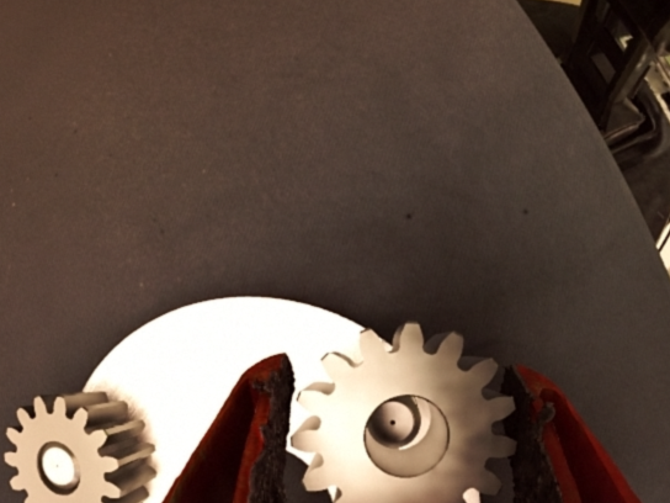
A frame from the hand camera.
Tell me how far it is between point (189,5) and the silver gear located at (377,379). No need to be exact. 17cm
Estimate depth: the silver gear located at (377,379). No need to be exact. 9cm
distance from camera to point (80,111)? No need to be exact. 17cm
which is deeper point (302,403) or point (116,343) Point (116,343)
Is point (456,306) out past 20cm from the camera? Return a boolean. False
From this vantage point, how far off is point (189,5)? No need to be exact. 18cm
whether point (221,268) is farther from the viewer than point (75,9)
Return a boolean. False
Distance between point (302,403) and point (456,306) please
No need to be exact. 8cm
